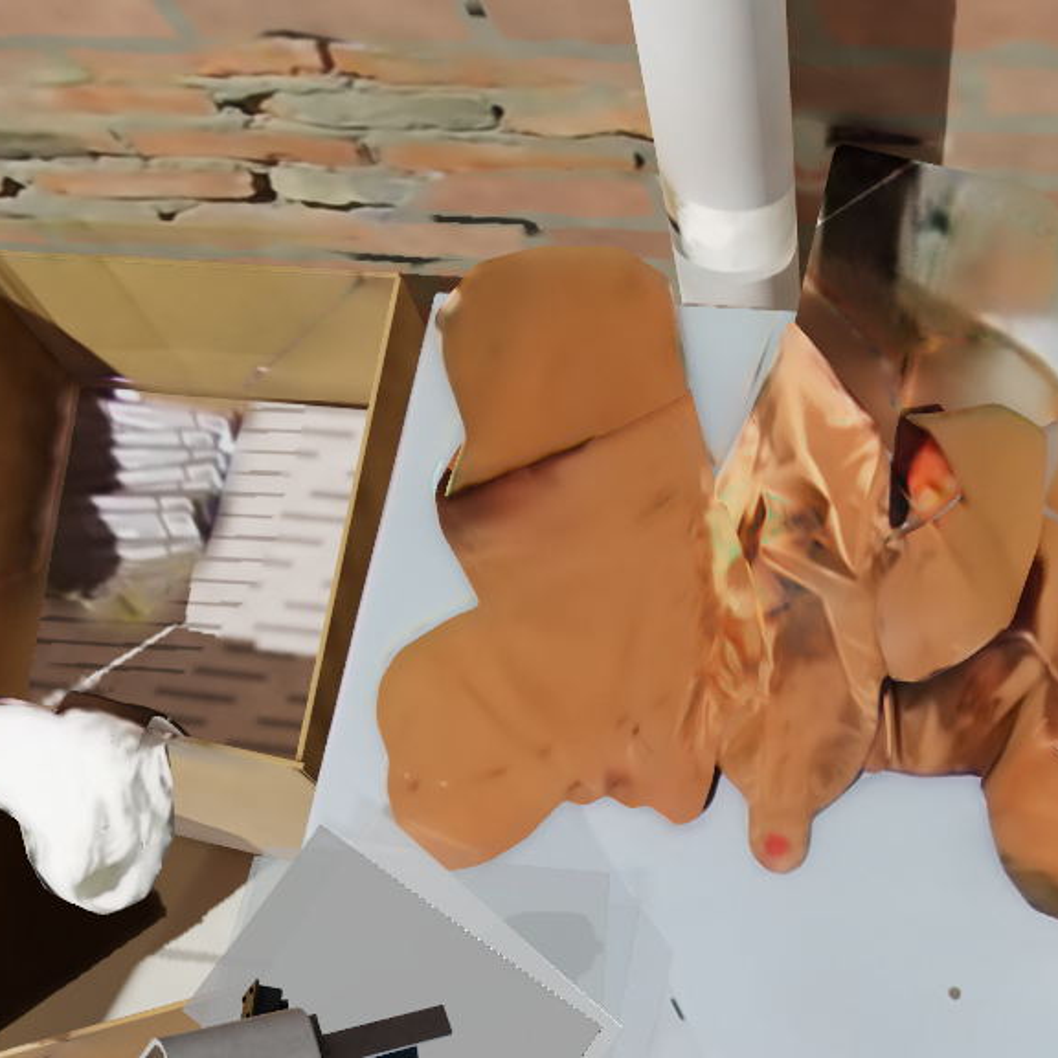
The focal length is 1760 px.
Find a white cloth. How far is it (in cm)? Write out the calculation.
Position in the image: (98, 862)
Edge pixels: (32, 864), (104, 696)
Span in the image = √((104 - 32)² + (864 - 696)²) = 183 px
Real span ≈ 15.1 cm
Depth = focal length × real span / span in the image = 1760 × 15.1 / 183 = 145.2 cm
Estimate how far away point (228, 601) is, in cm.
176.3
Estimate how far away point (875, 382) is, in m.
1.300
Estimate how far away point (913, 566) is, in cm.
120.6
